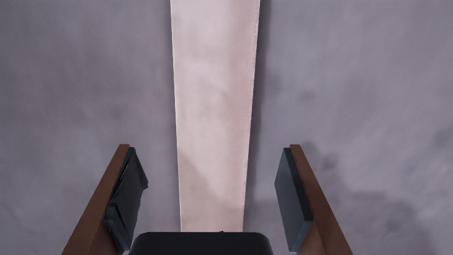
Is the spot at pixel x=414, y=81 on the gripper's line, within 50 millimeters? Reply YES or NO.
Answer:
NO
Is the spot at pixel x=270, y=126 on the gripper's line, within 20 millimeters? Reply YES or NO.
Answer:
NO
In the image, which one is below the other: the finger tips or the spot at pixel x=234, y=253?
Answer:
The spot at pixel x=234, y=253 appears below the finger tips in the image.
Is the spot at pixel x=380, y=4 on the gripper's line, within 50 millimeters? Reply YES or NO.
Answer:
NO
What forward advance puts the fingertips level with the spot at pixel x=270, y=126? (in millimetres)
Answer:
The spot at pixel x=270, y=126 is 38 millimeters ahead.
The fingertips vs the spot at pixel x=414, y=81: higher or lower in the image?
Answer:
In the image, the fingertips appear lower than the spot at pixel x=414, y=81.
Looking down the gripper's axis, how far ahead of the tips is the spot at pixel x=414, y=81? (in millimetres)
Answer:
Looks like 48 millimeters.
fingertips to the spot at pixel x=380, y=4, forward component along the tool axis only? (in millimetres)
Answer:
Looks like 60 millimeters.
